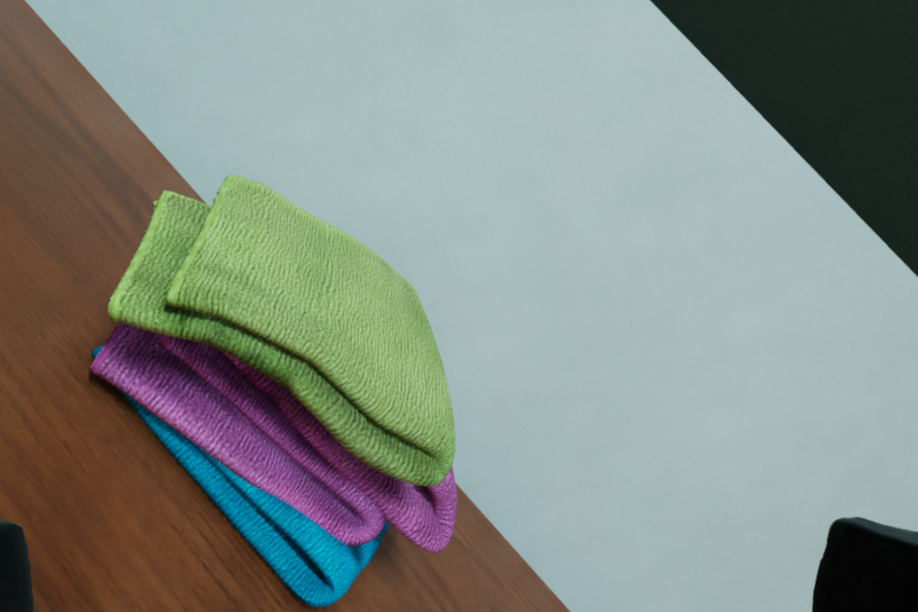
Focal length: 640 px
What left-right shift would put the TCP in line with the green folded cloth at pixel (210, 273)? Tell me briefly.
70 mm left, approximately.
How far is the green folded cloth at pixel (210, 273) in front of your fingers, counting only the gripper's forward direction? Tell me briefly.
179 mm forward.
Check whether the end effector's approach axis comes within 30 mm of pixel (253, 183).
nope
